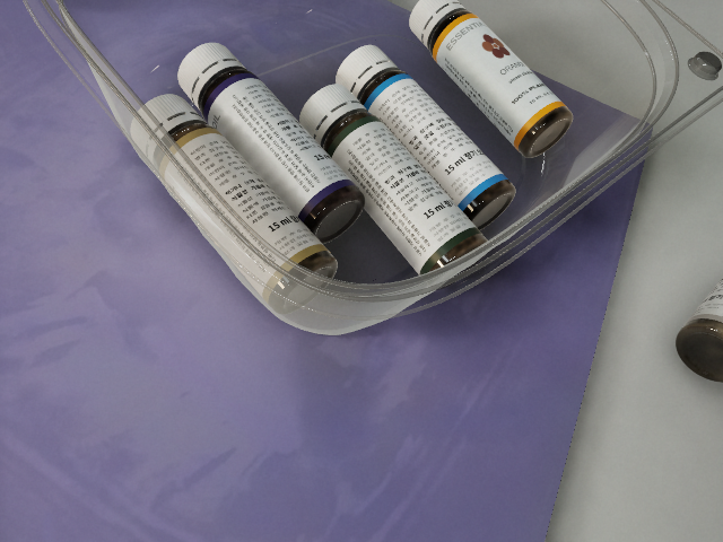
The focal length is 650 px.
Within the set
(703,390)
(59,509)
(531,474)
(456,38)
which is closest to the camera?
(59,509)

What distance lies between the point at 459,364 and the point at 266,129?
0.096 meters

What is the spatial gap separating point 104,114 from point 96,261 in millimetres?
61

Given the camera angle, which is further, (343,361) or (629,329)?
(629,329)

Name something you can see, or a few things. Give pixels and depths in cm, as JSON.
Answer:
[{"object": "white bottle", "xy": [512, 81], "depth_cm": 24.4}]

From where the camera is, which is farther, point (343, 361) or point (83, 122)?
point (83, 122)

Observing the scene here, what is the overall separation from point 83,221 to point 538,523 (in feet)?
0.533

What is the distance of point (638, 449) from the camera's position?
20.5 centimetres

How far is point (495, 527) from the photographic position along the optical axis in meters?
0.179

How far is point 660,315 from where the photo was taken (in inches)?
9.27

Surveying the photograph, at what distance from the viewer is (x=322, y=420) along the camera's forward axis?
185 millimetres

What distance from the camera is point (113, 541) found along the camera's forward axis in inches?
6.23

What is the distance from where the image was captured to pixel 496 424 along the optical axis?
19.6cm

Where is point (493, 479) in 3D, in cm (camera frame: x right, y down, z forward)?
(3.8, 6.0, 18.6)

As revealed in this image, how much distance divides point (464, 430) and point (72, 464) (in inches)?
4.24

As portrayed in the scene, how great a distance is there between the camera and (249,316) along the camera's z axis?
19.8cm

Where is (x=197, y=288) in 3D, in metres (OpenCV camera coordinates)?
(-0.050, 0.005, 0.199)

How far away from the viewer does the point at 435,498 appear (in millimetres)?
180
